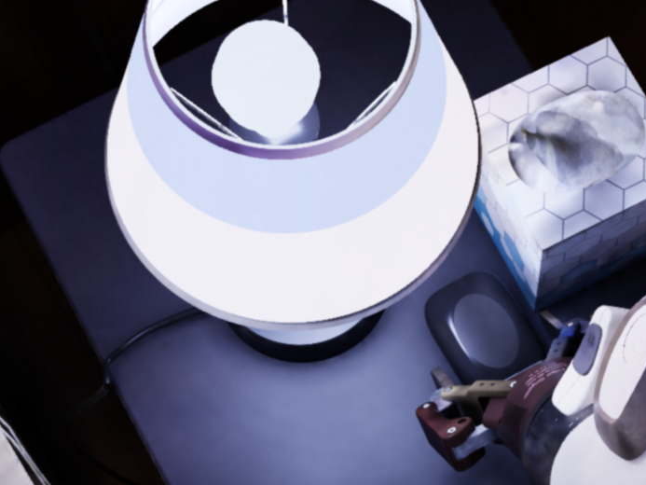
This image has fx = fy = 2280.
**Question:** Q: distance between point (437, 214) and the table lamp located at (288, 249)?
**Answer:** approx 0.1 m

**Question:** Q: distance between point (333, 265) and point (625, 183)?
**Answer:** approx 0.3 m

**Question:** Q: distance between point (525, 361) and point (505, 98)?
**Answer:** approx 0.2 m

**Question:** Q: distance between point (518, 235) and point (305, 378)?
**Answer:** approx 0.2 m

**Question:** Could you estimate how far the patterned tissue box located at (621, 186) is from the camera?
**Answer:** Around 1.4 m.

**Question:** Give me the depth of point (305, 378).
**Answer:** The camera is 1.5 m from point (305, 378).

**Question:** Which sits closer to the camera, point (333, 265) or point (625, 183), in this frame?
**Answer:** Point (333, 265) sits closer.

